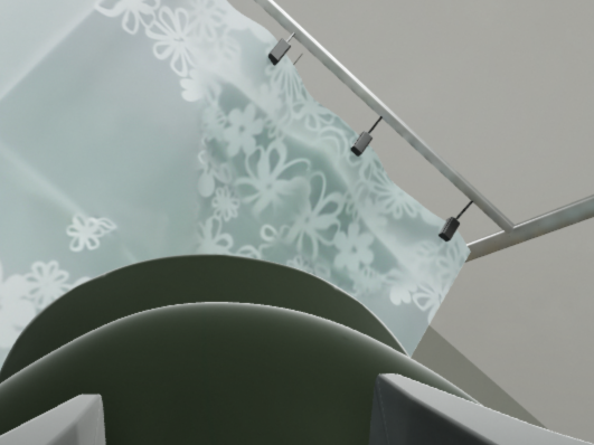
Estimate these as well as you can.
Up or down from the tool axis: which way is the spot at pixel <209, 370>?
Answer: down
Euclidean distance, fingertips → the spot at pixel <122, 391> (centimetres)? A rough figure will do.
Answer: 4 cm
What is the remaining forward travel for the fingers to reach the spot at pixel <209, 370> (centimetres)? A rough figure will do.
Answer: 3 cm
